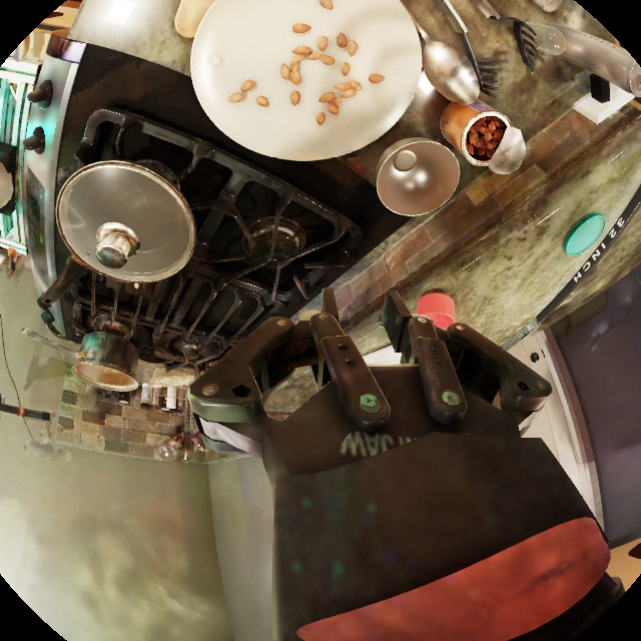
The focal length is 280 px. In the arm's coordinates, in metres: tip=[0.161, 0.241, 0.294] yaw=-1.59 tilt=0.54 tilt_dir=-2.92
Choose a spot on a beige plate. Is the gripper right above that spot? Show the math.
Beige plate: pixel (253, 32)
Where the gripper would land: (311, 137)
Gap right in the image ≈ -0.068 m
Gap up in the image ≈ 0.141 m
Image right, in the arm's axes = (cos(yaw), sin(yaw)) = (cos(-1.59), sin(-1.59)) = (-0.019, -1.000)
Image up, in the arm's axes = (-sin(yaw), cos(yaw)) = (1.000, -0.019)
Move = gap right · image right + gap up · image up = -0.068 · (-0.019, -1.000) + 0.141 · (1.000, -0.019) = (0.142, 0.065) m
Target = tip + move = (0.161, 0.241) + (0.142, 0.065) = (0.303, 0.306) m
Distance to move = √(0.142² + 0.065²) = 0.156 m
Lined up (within 0.02 m)? 0.156 ≥ 0.02, so no
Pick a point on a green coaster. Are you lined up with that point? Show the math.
Green coaster: pixel (580, 239)
Where the gripper would land: (311, 137)
Gap right in the image ≈ 0.383 m
Gap up in the image ≈ -0.015 m
Image right, in the arm's axes = (cos(yaw), sin(yaw)) = (cos(-1.59), sin(-1.59)) = (-0.019, -1.000)
Image up, in the arm's axes = (-sin(yaw), cos(yaw)) = (1.000, -0.019)
Move = gap right · image right + gap up · image up = 0.383 · (-0.019, -1.000) + (-0.015) · (1.000, -0.019) = (-0.022, -0.383) m
Target = tip + move = (0.161, 0.241) + (-0.022, -0.383) = (0.139, -0.142) m
Distance to move = √((-0.022)² + (-0.383)²) = 0.384 m
Lined up (within 0.02 m)? 0.384 ≥ 0.02, so no
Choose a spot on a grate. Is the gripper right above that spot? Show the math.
Grate: pixel (146, 125)
Where the gripper would land: (311, 137)
Gap right in the image ≈ -0.200 m
Gap up in the image ≈ 0.050 m
Image right, in the arm's axes = (cos(yaw), sin(yaw)) = (cos(-1.59), sin(-1.59)) = (-0.019, -1.000)
Image up, in the arm's axes = (-sin(yaw), cos(yaw)) = (1.000, -0.019)
Move = gap right · image right + gap up · image up = -0.200 · (-0.019, -1.000) + 0.050 · (1.000, -0.019) = (0.054, 0.199) m
Target = tip + move = (0.161, 0.241) + (0.054, 0.199) = (0.215, 0.440) m
Distance to move = √(0.054² + 0.199²) = 0.206 m
Lined up (within 0.02 m)? 0.206 ≥ 0.02, so no
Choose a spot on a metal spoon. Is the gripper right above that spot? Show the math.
Metal spoon: pixel (451, 76)
Where the gripper would land: (311, 137)
Gap right in the image ≈ 0.171 m
Gap up in the image ≈ 0.111 m
Image right, in the arm's axes = (cos(yaw), sin(yaw)) = (cos(-1.59), sin(-1.59)) = (-0.019, -1.000)
Image up, in the arm's axes = (-sin(yaw), cos(yaw)) = (1.000, -0.019)
Move = gap right · image right + gap up · image up = 0.171 · (-0.019, -1.000) + 0.111 · (1.000, -0.019) = (0.108, -0.173) m
Target = tip + move = (0.161, 0.241) + (0.108, -0.173) = (0.269, 0.068) m
Distance to move = √(0.108² + (-0.173)²) = 0.204 m
Lined up (within 0.02 m)? 0.204 ≥ 0.02, so no
